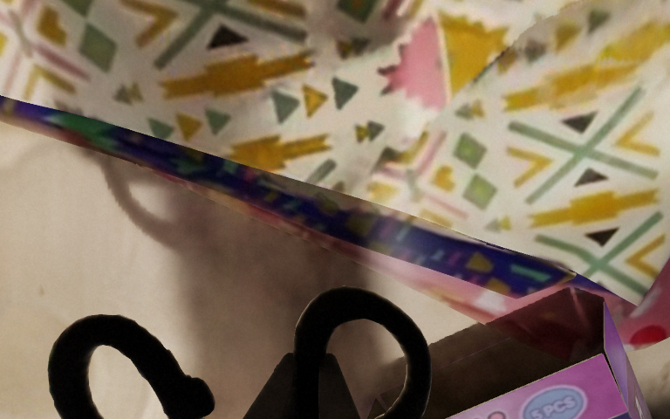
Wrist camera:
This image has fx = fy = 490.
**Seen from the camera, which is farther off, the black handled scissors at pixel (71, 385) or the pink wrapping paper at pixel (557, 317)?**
the pink wrapping paper

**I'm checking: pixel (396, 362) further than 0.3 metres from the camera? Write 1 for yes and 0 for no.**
0

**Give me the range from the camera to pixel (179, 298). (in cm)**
19.2 centimetres

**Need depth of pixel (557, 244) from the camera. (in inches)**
7.1 inches

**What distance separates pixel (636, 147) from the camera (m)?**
0.167 metres

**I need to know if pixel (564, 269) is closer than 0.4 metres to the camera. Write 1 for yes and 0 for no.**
1

